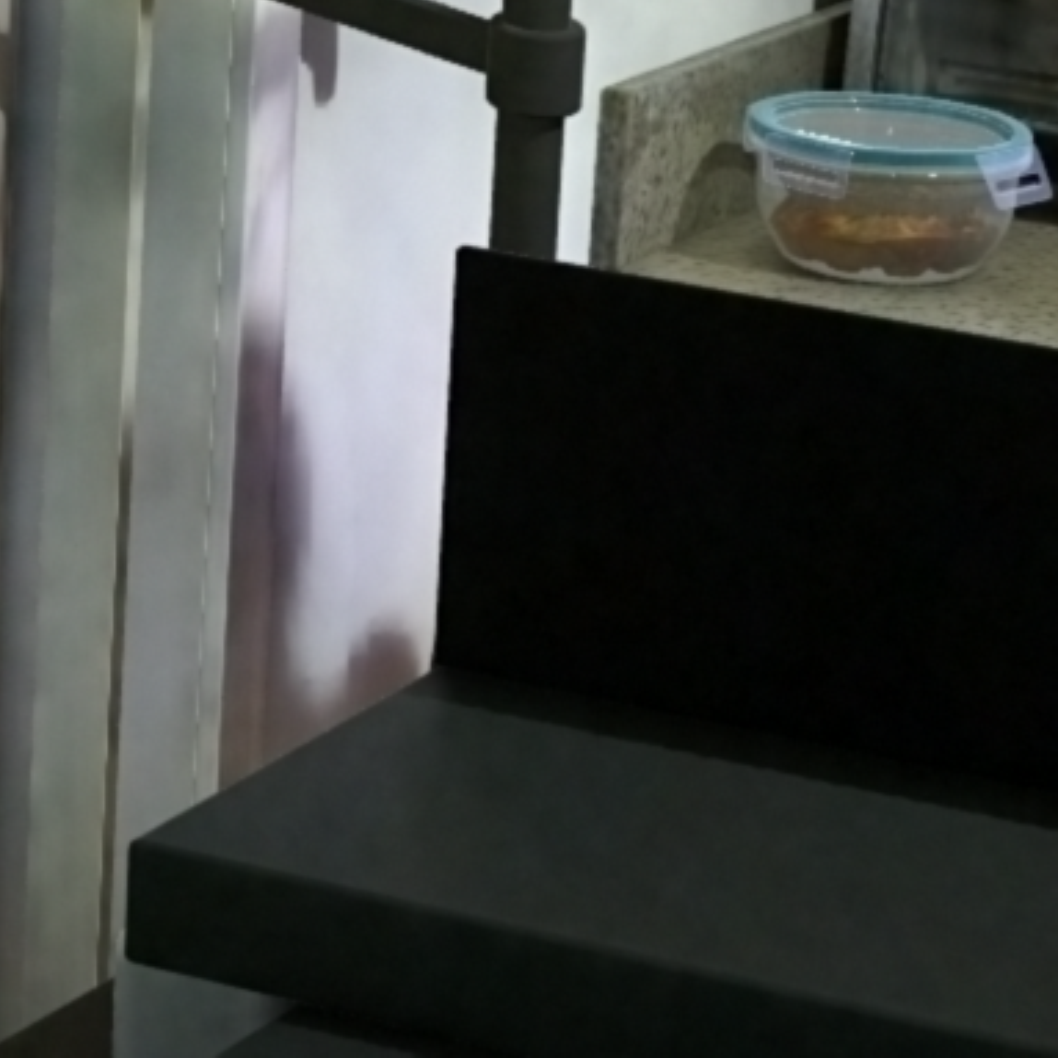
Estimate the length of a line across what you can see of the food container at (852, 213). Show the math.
Actual size: about 14.0 cm
Edge pixels: (757, 197), (999, 240)
Apparent size = sqrt((999 - 757)^2 + (240 - 197)^2) = 246 px
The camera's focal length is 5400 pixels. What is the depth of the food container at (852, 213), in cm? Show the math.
Distance = focal length * actual size / apparent size = 5400 * 14.0 / 246 = 307.3 cm
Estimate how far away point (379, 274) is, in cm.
281.9
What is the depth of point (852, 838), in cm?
208.0
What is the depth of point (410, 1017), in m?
1.992
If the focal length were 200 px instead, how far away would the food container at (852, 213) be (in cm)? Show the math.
Distance = focal length * actual size / apparent size = 200 * 14.0 / 246 = 11.4 cm
